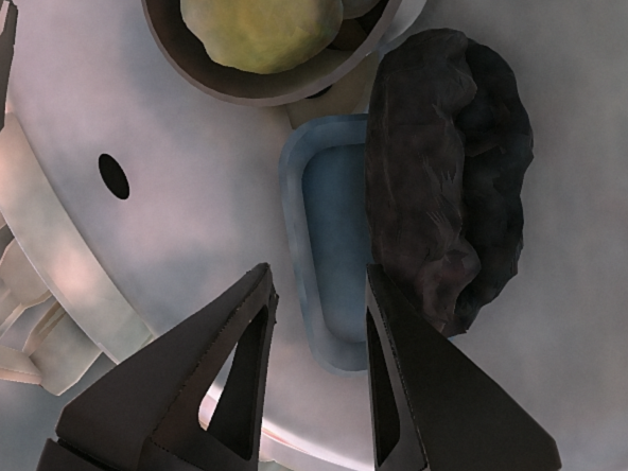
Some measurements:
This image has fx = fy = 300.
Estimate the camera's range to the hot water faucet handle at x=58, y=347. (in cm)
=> 11.0
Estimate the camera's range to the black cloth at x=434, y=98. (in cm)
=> 6.6
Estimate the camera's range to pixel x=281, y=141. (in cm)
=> 15.9
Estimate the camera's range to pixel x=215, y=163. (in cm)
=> 15.1
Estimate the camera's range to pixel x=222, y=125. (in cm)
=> 14.9
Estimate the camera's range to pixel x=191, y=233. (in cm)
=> 14.8
